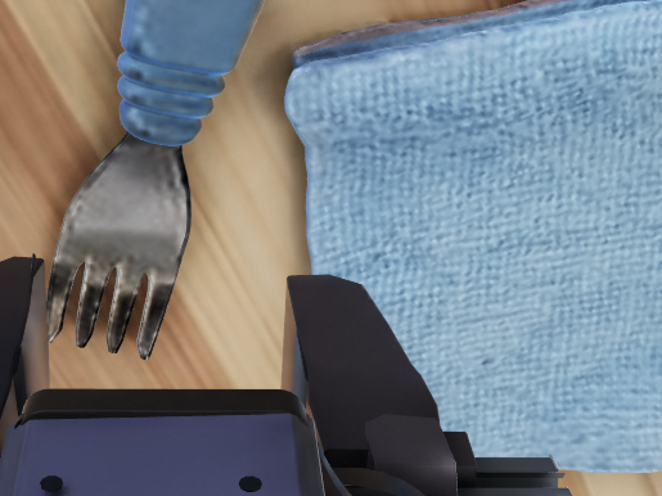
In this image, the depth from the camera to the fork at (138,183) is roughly 213mm.
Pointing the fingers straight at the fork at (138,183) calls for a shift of 5mm to the left and 3mm up.
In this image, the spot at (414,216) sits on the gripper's right.
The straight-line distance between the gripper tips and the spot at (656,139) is 105mm.
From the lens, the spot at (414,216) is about 218mm away.
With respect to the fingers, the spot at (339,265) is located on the right.
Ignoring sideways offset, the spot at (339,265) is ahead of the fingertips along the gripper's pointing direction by 44mm.
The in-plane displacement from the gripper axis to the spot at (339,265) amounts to 35mm to the right and 15mm down.
